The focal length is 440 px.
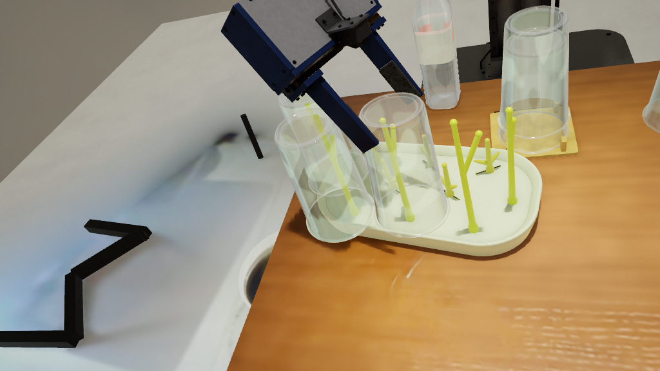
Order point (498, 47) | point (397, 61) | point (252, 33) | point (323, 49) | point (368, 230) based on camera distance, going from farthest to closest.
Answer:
point (498, 47) > point (368, 230) > point (397, 61) > point (323, 49) > point (252, 33)

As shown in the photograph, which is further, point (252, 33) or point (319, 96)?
point (319, 96)

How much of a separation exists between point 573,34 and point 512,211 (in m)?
0.94

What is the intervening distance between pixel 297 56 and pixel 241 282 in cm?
76.5

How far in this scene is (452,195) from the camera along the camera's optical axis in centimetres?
58.1

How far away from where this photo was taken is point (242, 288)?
1.05 metres

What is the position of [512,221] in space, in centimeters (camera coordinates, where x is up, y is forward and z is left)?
(-4.4, 53.3, -22.0)

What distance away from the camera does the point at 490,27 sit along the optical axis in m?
1.11

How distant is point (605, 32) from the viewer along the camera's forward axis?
1.19 metres

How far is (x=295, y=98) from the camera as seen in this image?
1.424ft

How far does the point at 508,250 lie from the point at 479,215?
0.05 m

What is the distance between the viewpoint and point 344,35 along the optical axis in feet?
1.40

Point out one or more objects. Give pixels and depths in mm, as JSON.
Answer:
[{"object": "yellow cup holder", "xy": [570, 143], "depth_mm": 616}, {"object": "clear plastic cup", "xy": [418, 177], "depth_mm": 478}, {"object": "clear plastic bottle", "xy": [434, 78], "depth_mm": 714}]

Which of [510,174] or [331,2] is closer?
[331,2]

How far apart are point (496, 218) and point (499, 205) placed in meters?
0.02

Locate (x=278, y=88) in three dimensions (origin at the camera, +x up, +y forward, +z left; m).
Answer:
(0.095, 0.432, 0.051)

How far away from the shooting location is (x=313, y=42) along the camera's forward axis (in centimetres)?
42.4

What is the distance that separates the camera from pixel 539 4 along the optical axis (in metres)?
1.08
